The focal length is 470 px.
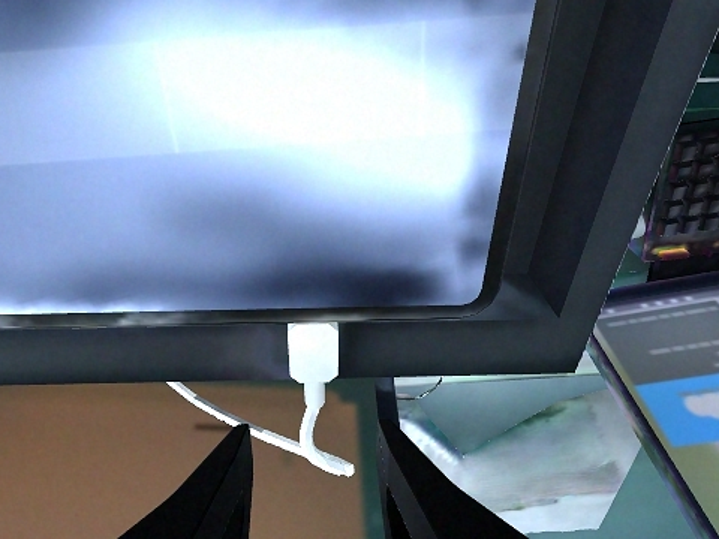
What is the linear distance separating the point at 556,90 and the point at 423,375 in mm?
80

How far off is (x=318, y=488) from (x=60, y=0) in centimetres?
36.6

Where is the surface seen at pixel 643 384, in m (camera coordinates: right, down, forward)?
(0.214, 0.087, 0.373)

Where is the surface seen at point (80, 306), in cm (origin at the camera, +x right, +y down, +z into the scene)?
(-6.5, 0.8, 10.2)

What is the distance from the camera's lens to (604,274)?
119 mm

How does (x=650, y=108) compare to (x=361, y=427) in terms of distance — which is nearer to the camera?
(x=650, y=108)

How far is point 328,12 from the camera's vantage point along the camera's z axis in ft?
0.259

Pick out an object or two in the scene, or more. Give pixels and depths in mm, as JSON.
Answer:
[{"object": "white cable plug", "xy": [321, 355], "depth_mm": 117}]

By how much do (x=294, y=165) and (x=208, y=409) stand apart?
0.128 m

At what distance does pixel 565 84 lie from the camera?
113mm

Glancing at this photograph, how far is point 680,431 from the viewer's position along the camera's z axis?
0.344 m

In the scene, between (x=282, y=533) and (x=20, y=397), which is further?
(x=20, y=397)

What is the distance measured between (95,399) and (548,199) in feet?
1.287

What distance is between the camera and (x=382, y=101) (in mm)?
87

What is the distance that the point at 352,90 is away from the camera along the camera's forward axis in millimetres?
86

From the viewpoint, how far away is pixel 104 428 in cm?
36.3

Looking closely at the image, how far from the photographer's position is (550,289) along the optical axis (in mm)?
130

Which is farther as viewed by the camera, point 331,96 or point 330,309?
point 330,309
